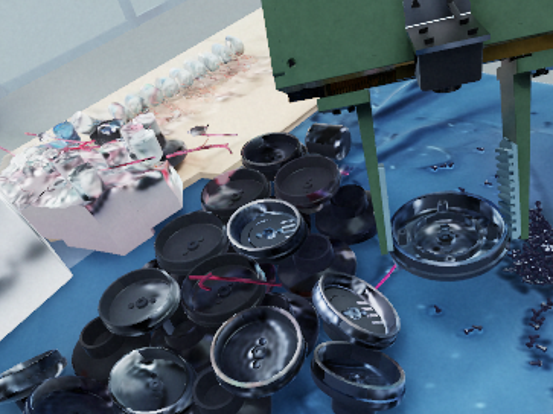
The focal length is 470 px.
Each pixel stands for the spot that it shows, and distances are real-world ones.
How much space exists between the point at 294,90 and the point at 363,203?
137mm

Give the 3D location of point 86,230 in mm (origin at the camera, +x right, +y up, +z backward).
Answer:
(-178, -23, -427)

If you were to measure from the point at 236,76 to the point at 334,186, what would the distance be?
352 millimetres

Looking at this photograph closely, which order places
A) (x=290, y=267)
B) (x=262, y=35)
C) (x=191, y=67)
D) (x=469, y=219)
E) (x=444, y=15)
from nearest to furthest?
(x=444, y=15) < (x=469, y=219) < (x=290, y=267) < (x=191, y=67) < (x=262, y=35)

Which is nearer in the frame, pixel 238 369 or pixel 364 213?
pixel 238 369

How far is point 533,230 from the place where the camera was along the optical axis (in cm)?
34.0

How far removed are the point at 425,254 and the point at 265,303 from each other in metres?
0.116

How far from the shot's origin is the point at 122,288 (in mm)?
343

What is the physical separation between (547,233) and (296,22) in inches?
9.25

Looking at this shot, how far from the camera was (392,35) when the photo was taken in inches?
8.84

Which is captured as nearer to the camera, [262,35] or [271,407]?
[271,407]

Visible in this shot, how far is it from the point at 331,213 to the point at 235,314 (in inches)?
5.30

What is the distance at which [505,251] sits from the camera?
24.3cm

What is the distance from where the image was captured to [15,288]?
383 millimetres

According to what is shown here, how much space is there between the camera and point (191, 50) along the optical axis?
80.0cm

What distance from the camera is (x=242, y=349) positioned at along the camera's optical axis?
0.278 metres

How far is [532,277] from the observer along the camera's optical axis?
1.020 ft

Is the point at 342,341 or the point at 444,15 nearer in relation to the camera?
the point at 444,15

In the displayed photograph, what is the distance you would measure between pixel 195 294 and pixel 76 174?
0.529ft

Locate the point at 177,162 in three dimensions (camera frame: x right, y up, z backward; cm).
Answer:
(-11.0, 4.8, -51.9)

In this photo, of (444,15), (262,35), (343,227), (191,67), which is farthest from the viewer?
(262,35)

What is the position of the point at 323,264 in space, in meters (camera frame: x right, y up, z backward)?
(0.034, -0.042, -0.334)

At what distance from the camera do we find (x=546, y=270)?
0.310 meters
